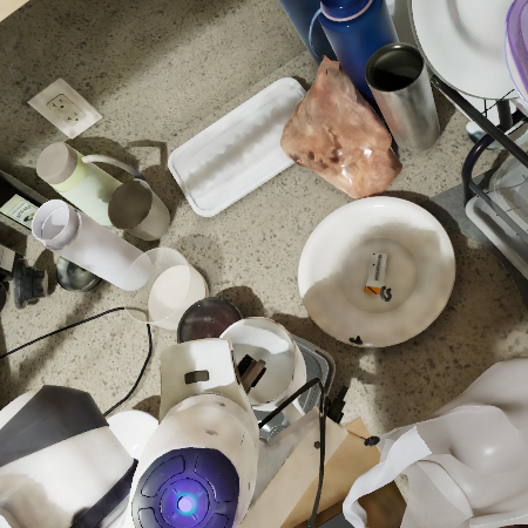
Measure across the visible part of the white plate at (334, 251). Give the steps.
Real span: about 22.6 cm
Opposite edges: (298, 271), (455, 271)
Span in the image = 455 - 298 = 157 px
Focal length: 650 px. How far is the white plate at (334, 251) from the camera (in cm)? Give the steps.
Depth = focal length * real span / span in the image = 650 * 22.6 / 157 = 93.6 cm
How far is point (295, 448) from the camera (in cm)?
58.3
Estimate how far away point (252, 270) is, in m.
1.053
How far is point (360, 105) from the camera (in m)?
0.988
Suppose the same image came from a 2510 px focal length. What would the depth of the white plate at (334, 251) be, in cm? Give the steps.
Depth = focal length * real span / span in the image = 2510 * 22.6 / 157 = 361.3 cm
